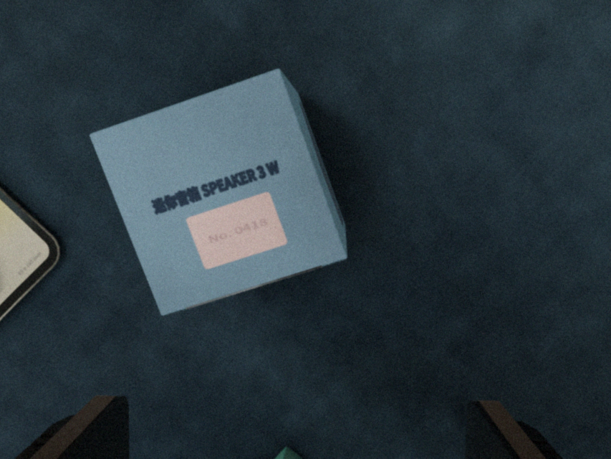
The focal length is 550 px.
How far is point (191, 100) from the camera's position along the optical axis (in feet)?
0.62

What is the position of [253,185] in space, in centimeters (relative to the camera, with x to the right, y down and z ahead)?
(-1.8, -1.5, 19.4)

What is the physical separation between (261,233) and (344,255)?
0.100 feet

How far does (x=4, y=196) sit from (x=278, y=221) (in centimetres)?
16.5

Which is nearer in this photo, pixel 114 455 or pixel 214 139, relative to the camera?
pixel 114 455

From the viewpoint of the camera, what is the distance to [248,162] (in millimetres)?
193

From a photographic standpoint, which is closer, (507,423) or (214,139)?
(507,423)

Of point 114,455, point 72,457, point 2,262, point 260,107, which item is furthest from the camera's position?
point 2,262

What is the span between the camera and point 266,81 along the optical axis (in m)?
0.19

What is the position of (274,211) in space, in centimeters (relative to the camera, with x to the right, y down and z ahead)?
(-1.1, -0.6, 19.5)

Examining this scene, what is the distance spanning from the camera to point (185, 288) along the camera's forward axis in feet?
0.66

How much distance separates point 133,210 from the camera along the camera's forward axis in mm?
198

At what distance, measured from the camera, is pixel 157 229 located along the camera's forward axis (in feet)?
0.65

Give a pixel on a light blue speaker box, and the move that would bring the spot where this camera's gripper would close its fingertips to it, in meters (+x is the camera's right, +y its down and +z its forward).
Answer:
(249, 196), offset (-0.018, -0.063, 0.048)

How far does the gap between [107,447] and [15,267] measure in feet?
0.63

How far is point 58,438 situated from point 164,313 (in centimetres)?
9.0

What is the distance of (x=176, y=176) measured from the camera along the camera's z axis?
195 mm

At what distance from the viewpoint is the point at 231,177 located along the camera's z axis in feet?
0.64
